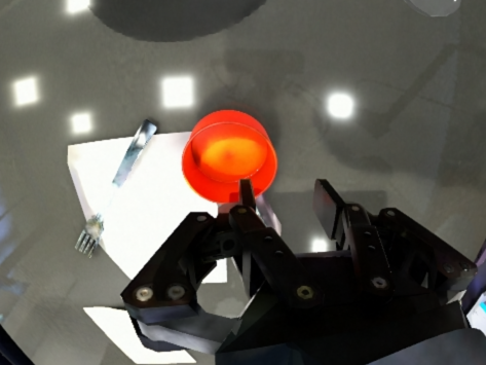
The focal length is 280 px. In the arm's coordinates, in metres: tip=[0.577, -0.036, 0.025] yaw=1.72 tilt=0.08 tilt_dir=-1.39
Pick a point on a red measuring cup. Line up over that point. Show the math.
Red measuring cup: pixel (251, 156)
Where the gripper would land: (277, 167)
Offset right in the picture ≈ -0.020 m
Offset up in the picture ≈ -0.003 m
Picture right, in the arm's axes = (cos(yaw), sin(yaw)) = (cos(1.72), sin(1.72)) = (-0.149, 0.989)
Picture up, in the arm's axes = (-sin(yaw), cos(yaw)) = (-0.989, -0.149)
Move = offset right × picture right + offset up × picture up = -0.020 × (-0.149, 0.989) + (-0.003) × (-0.989, -0.149) = (0.006, -0.019) m
Goal = tip + move = (0.577, -0.036) + (0.006, -0.019) = (0.583, -0.055) m
Distance to move = √(0.006² + (-0.019)²) = 0.01992 m
Already lined up (within 0.02 m)? 0.01992 < 0.02, so yes
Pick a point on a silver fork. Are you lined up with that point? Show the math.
Silver fork: pixel (142, 140)
Where the gripper would land: (277, 167)
Offset right in the picture ≈ -0.115 m
Offset up in the picture ≈ 0.014 m
Picture right, in the arm's axes = (cos(yaw), sin(yaw)) = (cos(1.72), sin(1.72)) = (-0.149, 0.989)
Picture up, in the arm's axes = (-sin(yaw), cos(yaw)) = (-0.989, -0.149)
Move = offset right × picture right + offset up × picture up = -0.115 × (-0.149, 0.989) + 0.014 × (-0.989, -0.149) = (0.003, -0.116) m
Goal = tip + move = (0.577, -0.036) + (0.003, -0.116) = (0.580, -0.152) m
Distance to move = √(0.003² + (-0.116)²) = 0.116 m
Lined up (within 0.02 m)? 0.116 ≥ 0.02, so no
